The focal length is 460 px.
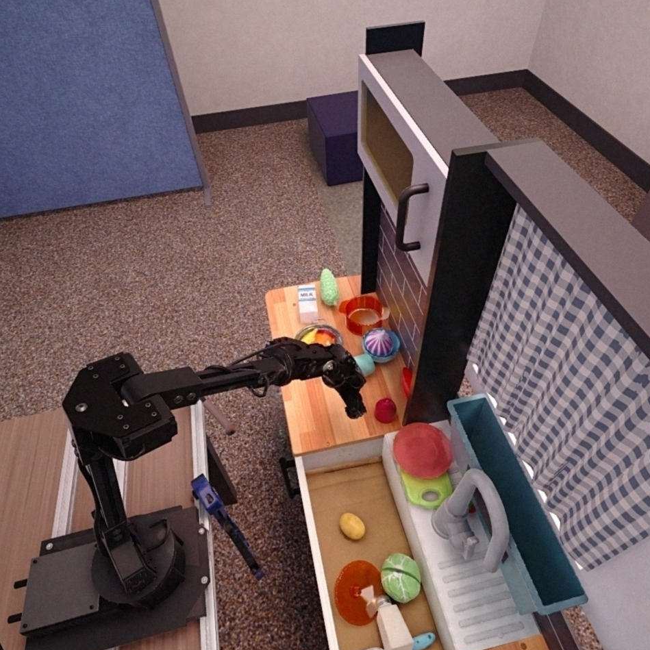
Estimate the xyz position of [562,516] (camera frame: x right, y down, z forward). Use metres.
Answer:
(0.251, 0.203, 0.489)

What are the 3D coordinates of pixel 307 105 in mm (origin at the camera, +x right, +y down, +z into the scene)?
(-85, -1083, 2236)

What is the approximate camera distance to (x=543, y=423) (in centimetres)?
47.5

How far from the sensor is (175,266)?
6.183ft

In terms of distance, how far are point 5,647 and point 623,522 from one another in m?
0.769

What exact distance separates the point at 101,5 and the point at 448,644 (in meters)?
2.058

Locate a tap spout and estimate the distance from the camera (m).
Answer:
(474, 477), 0.536 m

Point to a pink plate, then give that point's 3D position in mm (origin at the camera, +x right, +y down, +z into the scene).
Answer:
(429, 450), at (172, 207, 764)

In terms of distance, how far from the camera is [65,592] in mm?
598

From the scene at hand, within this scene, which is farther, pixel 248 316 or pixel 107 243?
pixel 107 243

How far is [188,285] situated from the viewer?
71.27 inches

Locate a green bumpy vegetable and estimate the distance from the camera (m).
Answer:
(330,296), 0.967 m

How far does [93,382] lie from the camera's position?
0.417 m

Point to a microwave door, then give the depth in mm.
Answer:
(397, 177), 586 mm

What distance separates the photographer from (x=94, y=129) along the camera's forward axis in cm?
189.7

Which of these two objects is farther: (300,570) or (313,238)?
(313,238)

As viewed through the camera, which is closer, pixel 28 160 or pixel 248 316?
pixel 248 316

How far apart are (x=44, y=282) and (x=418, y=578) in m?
1.809

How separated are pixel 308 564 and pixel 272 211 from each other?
4.832 feet

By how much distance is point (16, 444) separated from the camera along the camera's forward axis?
0.819 m

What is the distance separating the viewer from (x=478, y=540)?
593 mm
